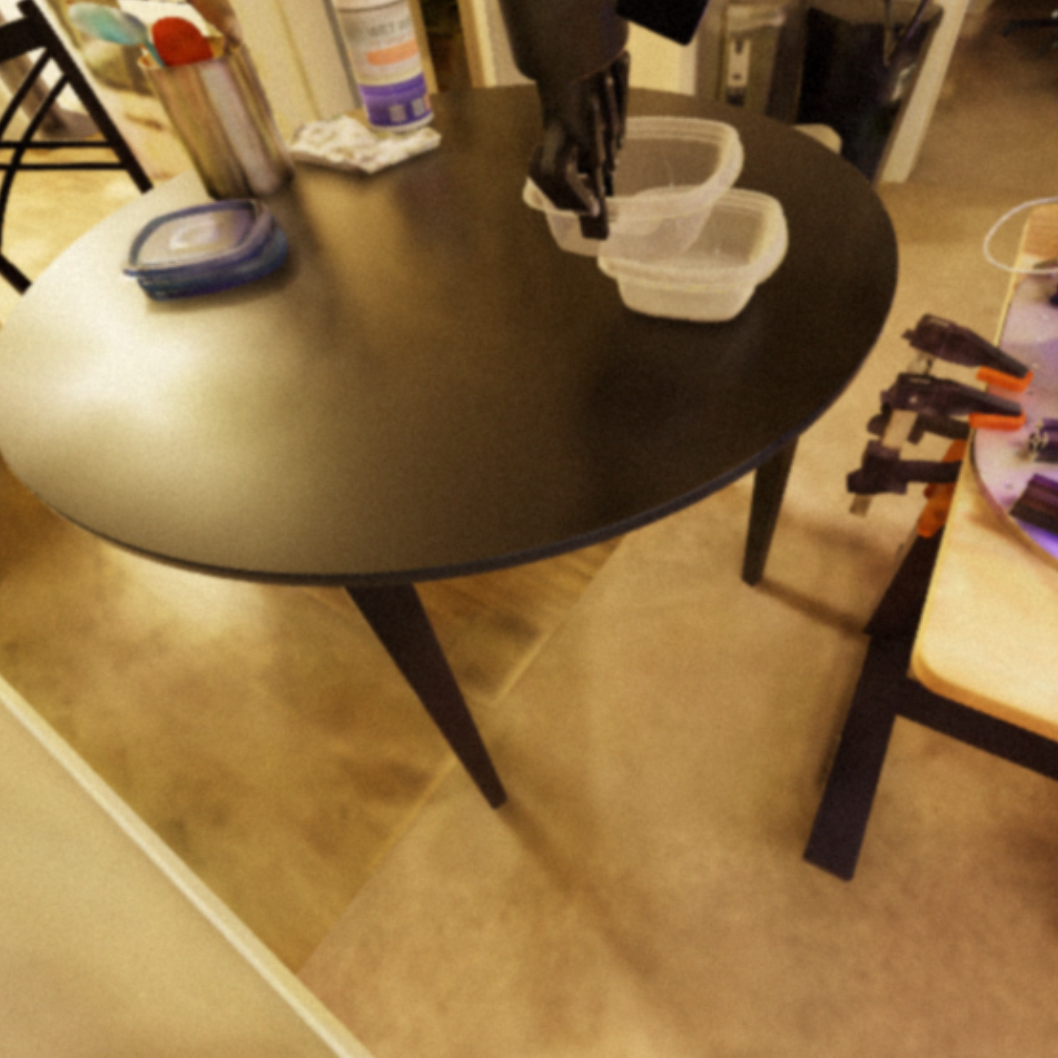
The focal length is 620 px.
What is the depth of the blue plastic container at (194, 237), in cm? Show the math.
Physical size ≈ 17.6 cm
Edge pixels: (122, 252), (271, 223)
Size in the image = √((271 - 122)² + (252 - 223)²) = 152 px
Distance = focal length · physical size / size in the image = 620 · 17.6 / 152 = 71.8 cm
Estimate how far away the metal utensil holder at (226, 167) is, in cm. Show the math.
Physical size ≈ 12.7 cm
Edge pixels: (177, 136), (266, 100)
Size in the image = √((266 - 177)² + (136 - 100)²) = 96 px
Distance = focal length · physical size / size in the image = 620 · 12.7 / 96 = 82.0 cm
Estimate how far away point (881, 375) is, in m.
1.691
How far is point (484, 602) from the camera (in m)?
1.344
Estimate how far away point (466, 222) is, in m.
0.792
